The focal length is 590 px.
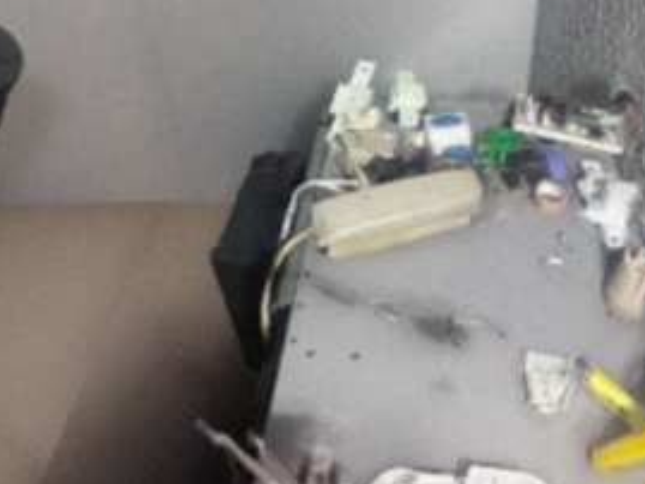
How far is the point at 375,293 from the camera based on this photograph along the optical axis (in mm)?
462

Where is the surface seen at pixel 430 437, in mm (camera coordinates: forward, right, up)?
(372, 73, -129)

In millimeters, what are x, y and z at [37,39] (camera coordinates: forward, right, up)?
(1253, -676, 504)

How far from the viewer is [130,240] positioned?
1519 millimetres

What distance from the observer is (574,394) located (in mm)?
382

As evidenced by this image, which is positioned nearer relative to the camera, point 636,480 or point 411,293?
point 636,480

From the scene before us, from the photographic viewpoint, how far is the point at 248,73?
1.276 m

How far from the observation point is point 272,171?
111.7 centimetres

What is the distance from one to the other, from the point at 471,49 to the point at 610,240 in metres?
0.791

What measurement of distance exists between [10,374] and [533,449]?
126.8 centimetres

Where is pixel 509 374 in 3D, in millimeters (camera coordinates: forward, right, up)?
(399, 134, -93)

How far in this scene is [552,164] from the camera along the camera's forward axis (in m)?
0.516

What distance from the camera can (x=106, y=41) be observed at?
4.095ft

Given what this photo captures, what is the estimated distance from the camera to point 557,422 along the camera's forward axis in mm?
368

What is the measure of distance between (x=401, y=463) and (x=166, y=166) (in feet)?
4.236

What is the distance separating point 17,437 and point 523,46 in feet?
4.478

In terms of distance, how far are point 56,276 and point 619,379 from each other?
1.417 meters

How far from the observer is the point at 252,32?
1198 mm

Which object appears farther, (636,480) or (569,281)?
(569,281)

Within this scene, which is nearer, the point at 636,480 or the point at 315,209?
the point at 636,480

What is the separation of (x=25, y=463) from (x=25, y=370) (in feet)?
0.826
